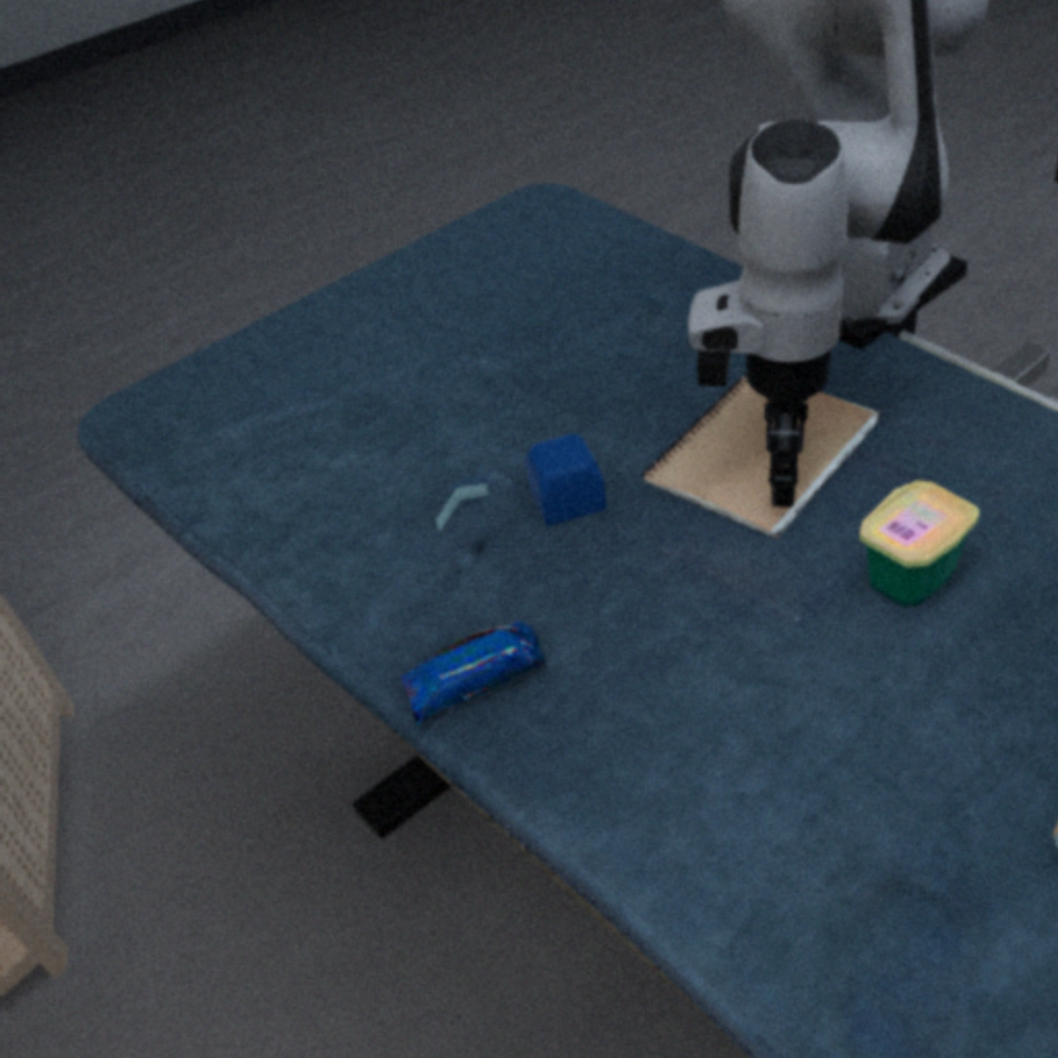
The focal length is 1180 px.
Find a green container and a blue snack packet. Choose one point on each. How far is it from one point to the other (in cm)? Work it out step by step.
Green container: pixel (912, 592), depth ≈ 101.6 cm
Blue snack packet: pixel (480, 668), depth ≈ 97.7 cm
Difference in the image plane ≈ 37.2 cm
Depth difference = 101.6 − 97.7 = 3.9 cm
Straight-line distance = √(difference in the image plane² + depth difference²) = √(37.2² + 3.9²) = 37.4 cm
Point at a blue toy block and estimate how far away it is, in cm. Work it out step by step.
Pixel: (579, 478)
Edge pixels: (553, 438), (576, 518)
Apparent size = √((576 − 553)² + (518 − 438)²) = 83 px
Real size ≈ 8.0 cm
Depth = focal length × real size / apparent size = 1180 × 8.0 / 83 = 113.7 cm
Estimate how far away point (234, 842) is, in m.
1.770
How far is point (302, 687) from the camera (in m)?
1.976
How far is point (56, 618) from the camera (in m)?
2.118
